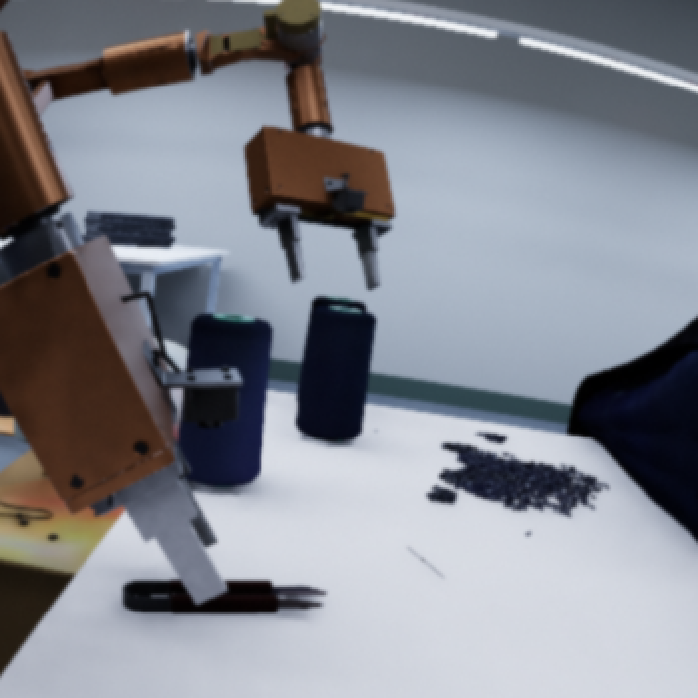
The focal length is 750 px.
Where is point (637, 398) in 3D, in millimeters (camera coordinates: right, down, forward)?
(253, 39, 630)

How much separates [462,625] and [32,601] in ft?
1.939

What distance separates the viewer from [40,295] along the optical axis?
0.238 m

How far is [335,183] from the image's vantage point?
0.779 meters

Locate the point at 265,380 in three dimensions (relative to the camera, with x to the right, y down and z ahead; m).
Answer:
(-0.057, 0.021, 0.516)

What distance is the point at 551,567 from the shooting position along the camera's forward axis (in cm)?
45.5

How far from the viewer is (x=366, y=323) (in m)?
0.652

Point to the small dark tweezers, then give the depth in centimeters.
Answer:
(166,601), 33.7 centimeters

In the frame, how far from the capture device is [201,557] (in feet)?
1.044

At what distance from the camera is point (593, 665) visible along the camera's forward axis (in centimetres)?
33.7

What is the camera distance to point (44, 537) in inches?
26.69

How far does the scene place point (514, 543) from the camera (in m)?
0.488

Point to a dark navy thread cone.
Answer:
(333, 384)
